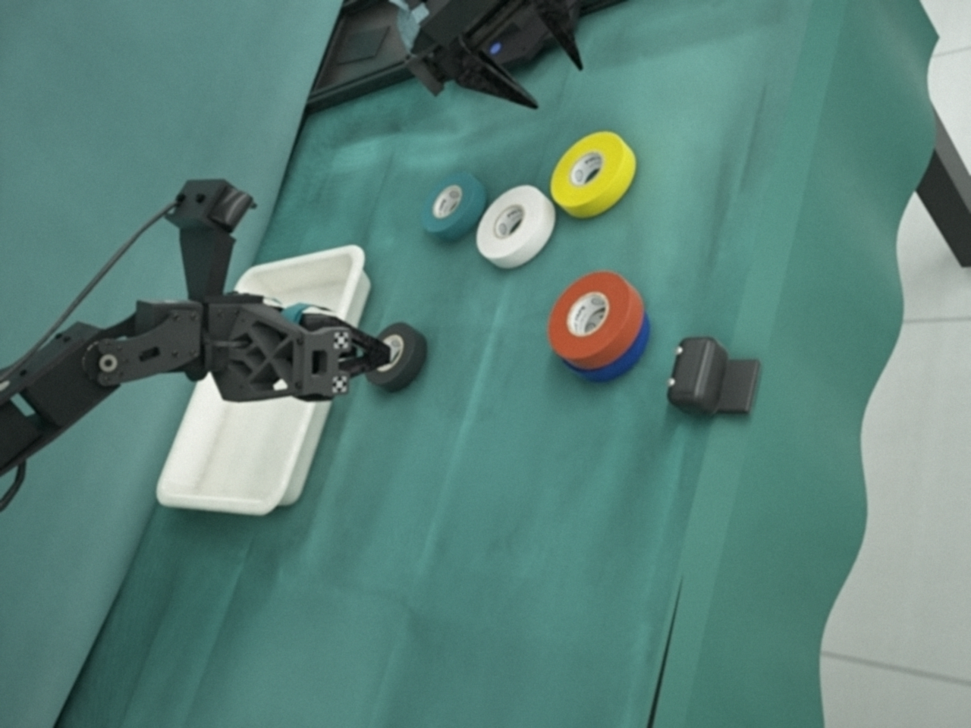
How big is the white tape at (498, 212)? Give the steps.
Physical size ≈ 7.5 cm
Edges: (487, 258), (543, 196)
Size in pixels = sqrt((543 - 487)^2 + (258 - 196)^2) = 84 px
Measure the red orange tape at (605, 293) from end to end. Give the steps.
Physical size ≈ 7.4 cm
Edges: (560, 355), (631, 285)
Size in pixels = sqrt((631 - 560)^2 + (355 - 285)^2) = 100 px
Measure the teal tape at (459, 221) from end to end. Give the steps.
Physical size ≈ 6.9 cm
Edges: (432, 234), (475, 179)
Size in pixels = sqrt((475 - 432)^2 + (234 - 179)^2) = 70 px
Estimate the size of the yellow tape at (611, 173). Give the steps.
Physical size ≈ 7.5 cm
Edges: (562, 206), (624, 143)
Size in pixels = sqrt((624 - 562)^2 + (206 - 143)^2) = 88 px
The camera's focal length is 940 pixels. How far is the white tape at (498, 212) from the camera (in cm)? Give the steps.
Distance from the camera = focal length * physical size / size in pixels = 940 * 7.5 / 84 = 83.9 cm
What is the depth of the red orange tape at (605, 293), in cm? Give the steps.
Distance from the camera = focal length * physical size / size in pixels = 940 * 7.4 / 100 = 69.6 cm
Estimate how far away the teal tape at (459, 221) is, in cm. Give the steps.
Distance from the camera = focal length * physical size / size in pixels = 940 * 6.9 / 70 = 92.7 cm
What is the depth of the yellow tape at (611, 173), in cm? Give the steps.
Distance from the camera = focal length * physical size / size in pixels = 940 * 7.5 / 88 = 80.1 cm
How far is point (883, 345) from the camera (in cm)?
76.9
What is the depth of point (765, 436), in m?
0.645
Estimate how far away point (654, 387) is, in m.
0.692
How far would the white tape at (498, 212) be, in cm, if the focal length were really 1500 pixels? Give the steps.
Distance from the camera = focal length * physical size / size in pixels = 1500 * 7.5 / 84 = 133.9 cm
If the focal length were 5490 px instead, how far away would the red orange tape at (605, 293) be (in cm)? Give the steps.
Distance from the camera = focal length * physical size / size in pixels = 5490 * 7.4 / 100 = 406.3 cm
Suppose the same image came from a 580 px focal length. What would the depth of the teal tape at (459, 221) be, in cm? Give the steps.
Distance from the camera = focal length * physical size / size in pixels = 580 * 6.9 / 70 = 57.2 cm
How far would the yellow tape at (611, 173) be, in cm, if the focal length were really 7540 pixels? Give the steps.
Distance from the camera = focal length * physical size / size in pixels = 7540 * 7.5 / 88 = 642.6 cm
